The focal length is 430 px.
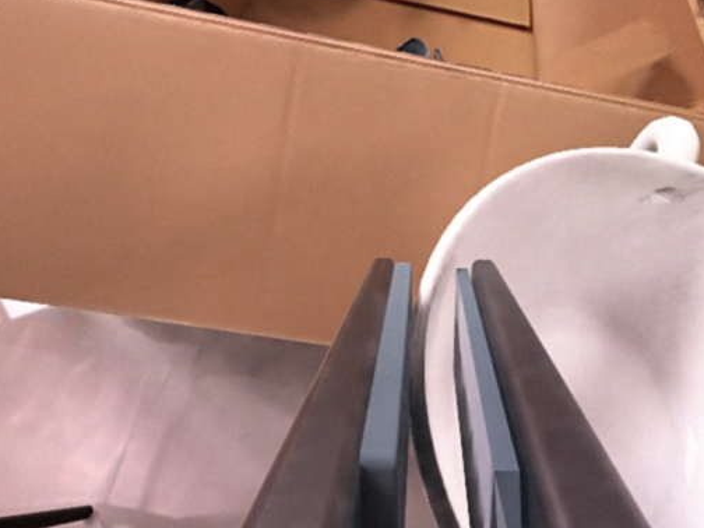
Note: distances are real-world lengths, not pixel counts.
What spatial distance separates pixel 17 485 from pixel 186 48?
78.9cm

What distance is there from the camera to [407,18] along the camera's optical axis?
55.6cm

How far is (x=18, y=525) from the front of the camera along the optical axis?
618mm

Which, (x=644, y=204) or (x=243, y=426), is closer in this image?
(x=644, y=204)

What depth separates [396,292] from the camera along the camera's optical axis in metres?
0.06

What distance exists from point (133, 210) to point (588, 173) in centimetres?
20.7

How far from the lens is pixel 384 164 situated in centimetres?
20.6

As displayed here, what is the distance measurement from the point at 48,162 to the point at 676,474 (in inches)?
10.67

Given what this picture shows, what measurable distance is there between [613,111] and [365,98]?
0.410 ft

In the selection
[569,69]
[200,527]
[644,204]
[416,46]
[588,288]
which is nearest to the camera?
[644,204]

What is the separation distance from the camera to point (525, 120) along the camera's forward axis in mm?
196

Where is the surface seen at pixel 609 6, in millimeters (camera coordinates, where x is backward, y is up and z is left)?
(-335, 235, -234)

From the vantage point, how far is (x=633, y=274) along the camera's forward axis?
0.10 meters

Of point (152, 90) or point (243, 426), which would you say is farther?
point (243, 426)

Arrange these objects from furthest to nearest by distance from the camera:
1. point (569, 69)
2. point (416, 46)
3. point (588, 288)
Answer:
1. point (569, 69)
2. point (416, 46)
3. point (588, 288)

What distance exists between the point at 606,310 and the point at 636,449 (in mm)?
35

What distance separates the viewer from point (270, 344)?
82.1cm

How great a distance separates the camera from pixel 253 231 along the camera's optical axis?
21.8 centimetres

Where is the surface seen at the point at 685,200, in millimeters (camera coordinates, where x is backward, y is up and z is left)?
(-83, 14, -74)

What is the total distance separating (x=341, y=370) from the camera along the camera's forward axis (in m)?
0.05

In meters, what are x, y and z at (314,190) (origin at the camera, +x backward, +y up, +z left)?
(-0.212, 0.037, 0.017)

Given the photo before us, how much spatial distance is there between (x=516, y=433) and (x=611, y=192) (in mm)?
74

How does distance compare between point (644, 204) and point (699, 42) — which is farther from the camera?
point (699, 42)
